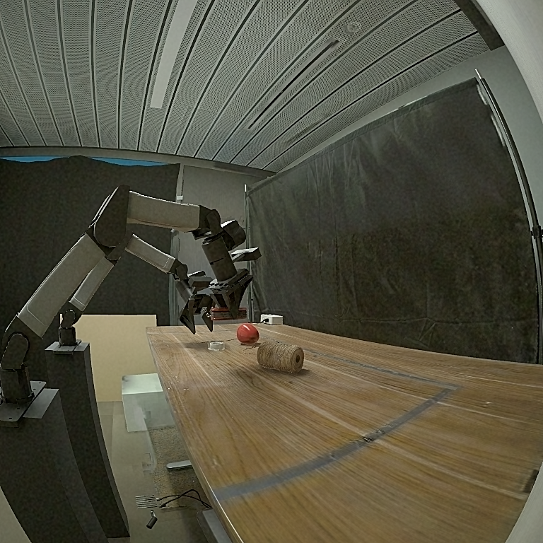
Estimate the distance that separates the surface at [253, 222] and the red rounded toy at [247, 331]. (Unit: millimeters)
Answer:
983mm
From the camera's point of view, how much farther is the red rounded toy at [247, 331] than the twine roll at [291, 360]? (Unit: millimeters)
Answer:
346mm
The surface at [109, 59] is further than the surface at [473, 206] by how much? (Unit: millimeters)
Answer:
451mm
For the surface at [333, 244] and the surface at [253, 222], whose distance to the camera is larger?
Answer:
the surface at [253, 222]
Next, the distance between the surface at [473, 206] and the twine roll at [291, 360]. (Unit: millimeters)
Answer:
685mm
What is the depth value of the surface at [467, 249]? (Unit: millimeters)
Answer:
670mm
